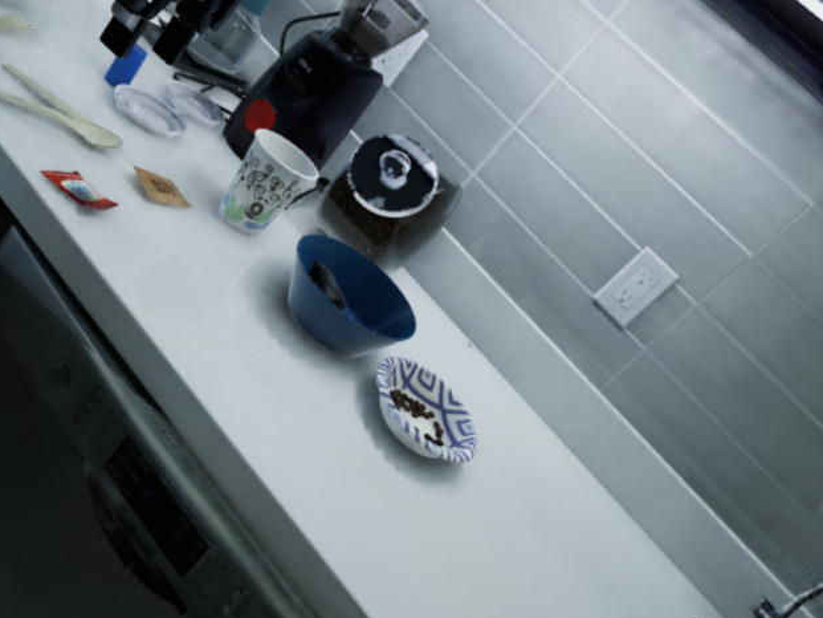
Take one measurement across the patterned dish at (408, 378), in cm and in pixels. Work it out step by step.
Real size: about 14.8 cm
Endpoints: (377, 366), (471, 460)
Size in the image = sqrt((471 - 377)^2 + (460 - 366)^2) = 133 px
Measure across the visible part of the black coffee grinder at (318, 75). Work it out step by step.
Real size: about 14.7 cm
Endpoints: (286, 51), (365, 111)
Size in the image = sqrt((365 - 286)^2 + (111 - 51)^2) = 99 px
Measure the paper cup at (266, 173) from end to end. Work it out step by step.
Real size: about 13.2 cm
Endpoints: (221, 219), (294, 146)
Size in the image = sqrt((294 - 221)^2 + (219 - 146)^2) = 103 px
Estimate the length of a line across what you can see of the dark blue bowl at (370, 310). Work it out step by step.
Real size: about 14.5 cm
Endpoints: (295, 253), (388, 345)
Size in the image = sqrt((388 - 295)^2 + (345 - 253)^2) = 131 px
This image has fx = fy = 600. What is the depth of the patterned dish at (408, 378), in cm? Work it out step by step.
Distance = focal length * real size / size in the image = 600 * 14.8 / 133 = 66.8 cm
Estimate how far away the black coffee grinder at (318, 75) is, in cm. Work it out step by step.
Distance = focal length * real size / size in the image = 600 * 14.7 / 99 = 89.1 cm
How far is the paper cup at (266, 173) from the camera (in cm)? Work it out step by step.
Distance = focal length * real size / size in the image = 600 * 13.2 / 103 = 76.9 cm
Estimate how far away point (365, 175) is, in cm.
83.3
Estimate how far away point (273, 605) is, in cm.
47.8
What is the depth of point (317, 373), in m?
0.644
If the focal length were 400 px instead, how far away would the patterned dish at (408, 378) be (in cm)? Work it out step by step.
Distance = focal length * real size / size in the image = 400 * 14.8 / 133 = 44.5 cm
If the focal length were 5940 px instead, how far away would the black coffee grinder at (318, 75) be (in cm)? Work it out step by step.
Distance = focal length * real size / size in the image = 5940 * 14.7 / 99 = 882.0 cm
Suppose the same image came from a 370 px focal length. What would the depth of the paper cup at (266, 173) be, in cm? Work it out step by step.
Distance = focal length * real size / size in the image = 370 * 13.2 / 103 = 47.4 cm
